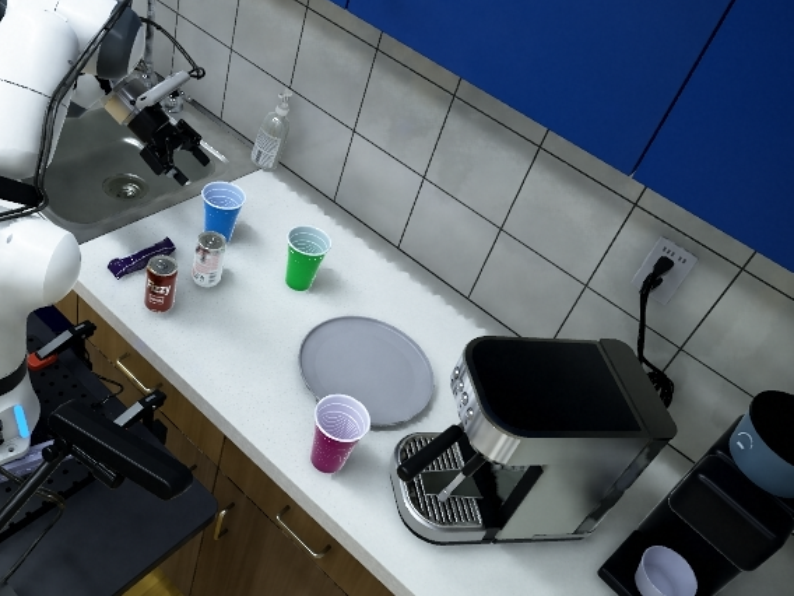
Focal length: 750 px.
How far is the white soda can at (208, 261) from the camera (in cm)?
148.7
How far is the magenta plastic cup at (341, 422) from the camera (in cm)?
124.7
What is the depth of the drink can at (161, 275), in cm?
141.1
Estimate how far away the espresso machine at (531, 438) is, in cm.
117.2
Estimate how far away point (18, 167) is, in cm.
90.0
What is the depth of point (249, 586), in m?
1.54
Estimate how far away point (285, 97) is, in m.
1.73
